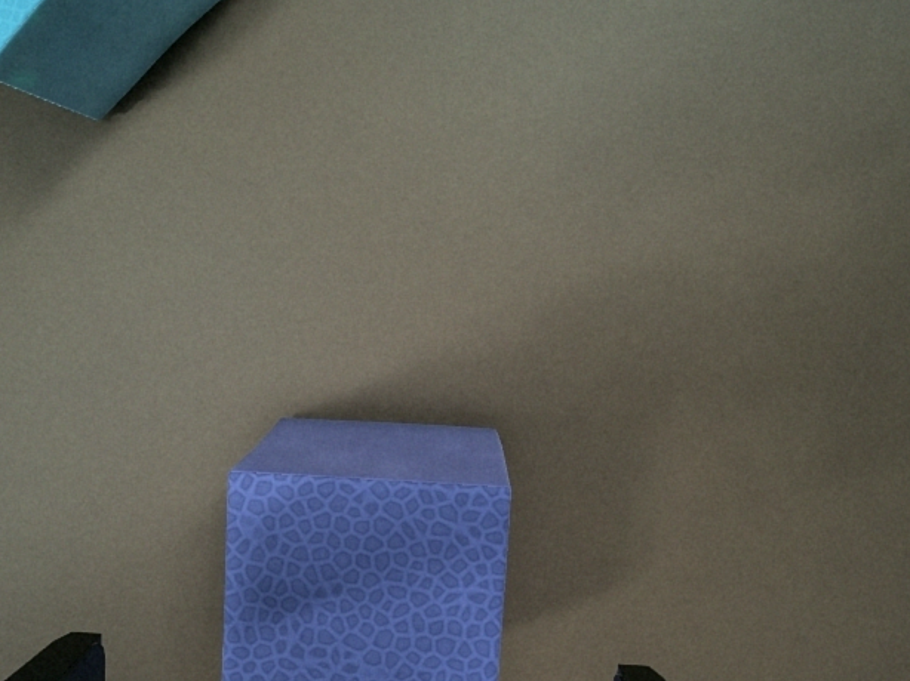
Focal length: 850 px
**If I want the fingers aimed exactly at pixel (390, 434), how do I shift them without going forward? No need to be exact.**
0 cm to the right and 3 cm up, then it's aligned.

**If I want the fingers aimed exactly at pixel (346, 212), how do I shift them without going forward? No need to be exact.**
1 cm to the left and 9 cm up, then it's aligned.

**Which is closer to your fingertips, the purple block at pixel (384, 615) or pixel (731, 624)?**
The purple block at pixel (384, 615).

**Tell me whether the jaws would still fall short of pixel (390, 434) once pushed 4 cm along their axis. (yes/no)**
Yes

